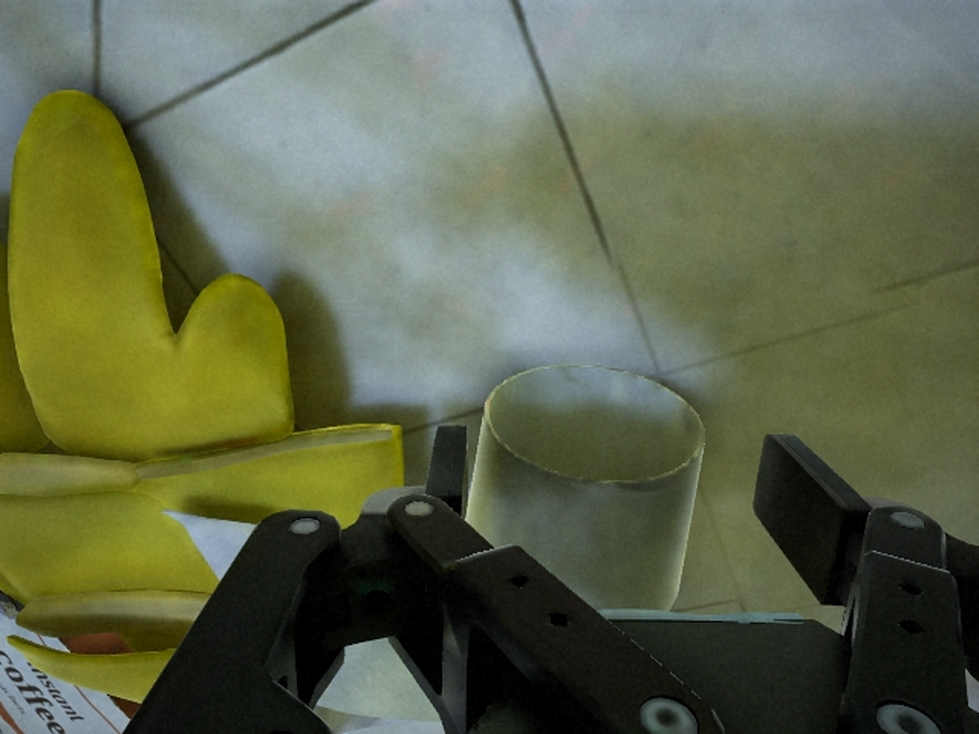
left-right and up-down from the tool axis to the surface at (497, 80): Left 0.03 m and up 0.09 m
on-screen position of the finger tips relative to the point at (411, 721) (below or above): Above
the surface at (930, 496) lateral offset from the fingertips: Right 0.11 m
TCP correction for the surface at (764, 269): Right 0.04 m and up 0.04 m
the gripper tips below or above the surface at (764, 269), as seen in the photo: Below
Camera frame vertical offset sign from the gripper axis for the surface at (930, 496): Down
